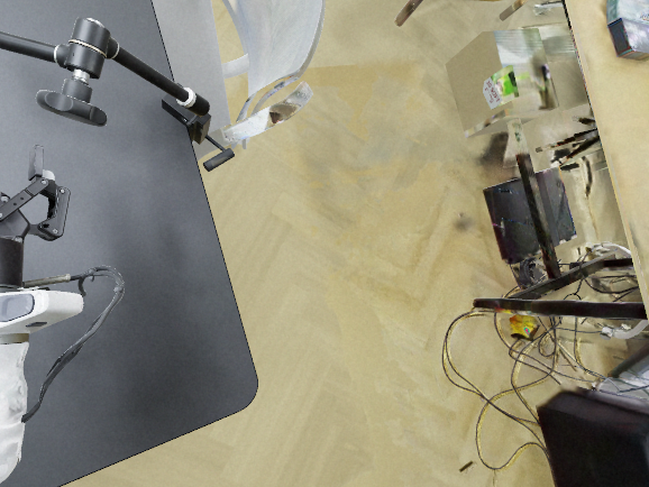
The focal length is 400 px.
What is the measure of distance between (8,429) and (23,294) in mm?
122

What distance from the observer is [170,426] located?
678 millimetres

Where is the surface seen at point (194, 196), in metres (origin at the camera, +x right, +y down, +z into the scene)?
(-0.246, -0.084, 0.735)

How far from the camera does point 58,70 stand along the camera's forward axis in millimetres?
681

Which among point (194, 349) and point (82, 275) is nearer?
point (82, 275)

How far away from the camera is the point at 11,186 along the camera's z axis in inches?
25.16

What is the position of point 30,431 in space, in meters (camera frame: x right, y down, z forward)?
(-0.449, 0.283, 0.612)

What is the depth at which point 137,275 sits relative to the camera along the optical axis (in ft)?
2.255

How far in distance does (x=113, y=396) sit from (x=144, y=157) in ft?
1.321

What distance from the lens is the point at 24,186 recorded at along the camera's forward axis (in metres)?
0.645

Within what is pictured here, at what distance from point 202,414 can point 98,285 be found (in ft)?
0.916

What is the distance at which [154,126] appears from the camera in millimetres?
725

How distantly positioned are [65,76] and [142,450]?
24.84 inches

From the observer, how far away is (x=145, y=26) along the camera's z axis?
0.739 m

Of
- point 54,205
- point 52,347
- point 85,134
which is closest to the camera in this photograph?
point 54,205

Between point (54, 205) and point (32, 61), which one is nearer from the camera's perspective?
point (54, 205)

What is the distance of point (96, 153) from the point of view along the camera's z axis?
2.252 ft
